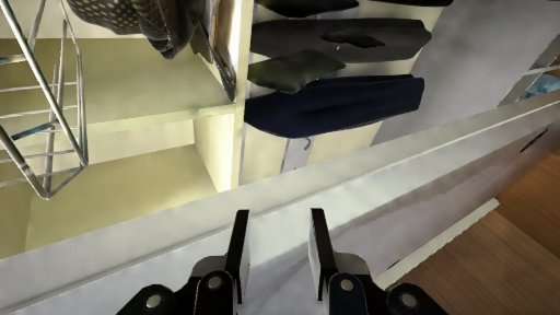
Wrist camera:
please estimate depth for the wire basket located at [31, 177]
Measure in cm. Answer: Its depth is about 17.9 centimetres.
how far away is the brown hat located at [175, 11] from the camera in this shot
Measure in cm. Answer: 31.8 centimetres from the camera.
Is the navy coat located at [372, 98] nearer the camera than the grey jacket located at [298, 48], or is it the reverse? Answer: The grey jacket, by the look of it.
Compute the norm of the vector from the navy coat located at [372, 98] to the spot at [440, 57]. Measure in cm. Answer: approx 45.6 centimetres
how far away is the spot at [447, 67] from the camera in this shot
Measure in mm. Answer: Close to 1027 millimetres.
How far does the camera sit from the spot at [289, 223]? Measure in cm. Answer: Approximately 20.0 centimetres.
